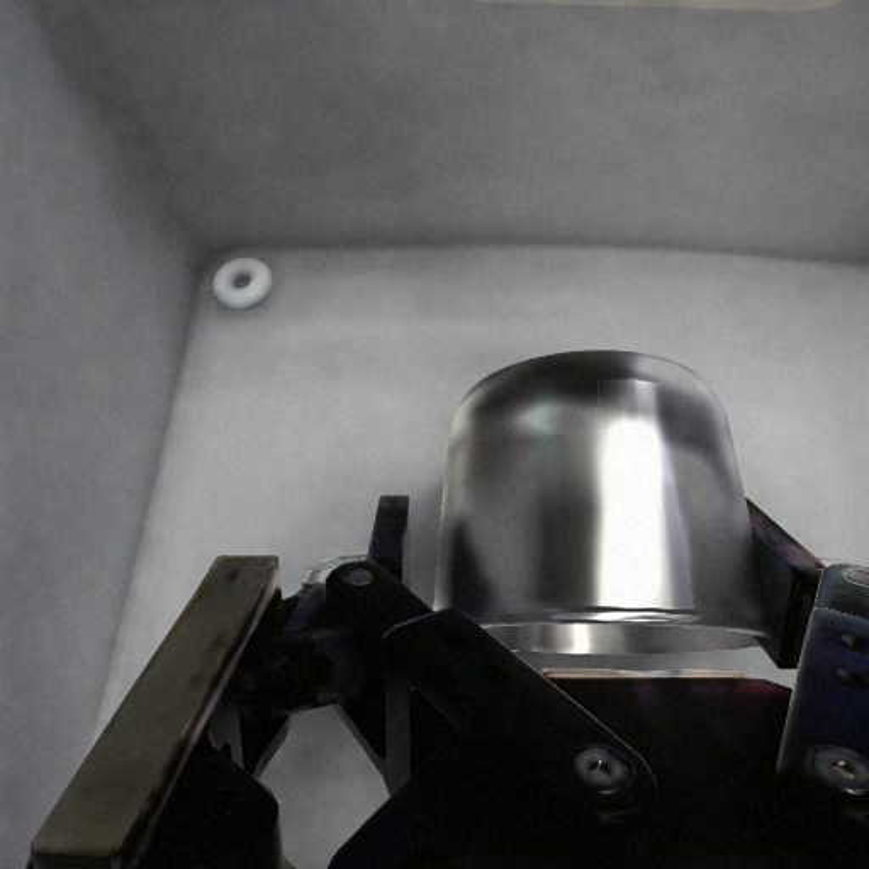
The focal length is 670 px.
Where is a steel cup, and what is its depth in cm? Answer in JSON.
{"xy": [593, 547], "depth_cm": 12.4}
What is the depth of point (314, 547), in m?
0.202
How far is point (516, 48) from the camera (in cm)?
17.4
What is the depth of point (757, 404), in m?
0.218
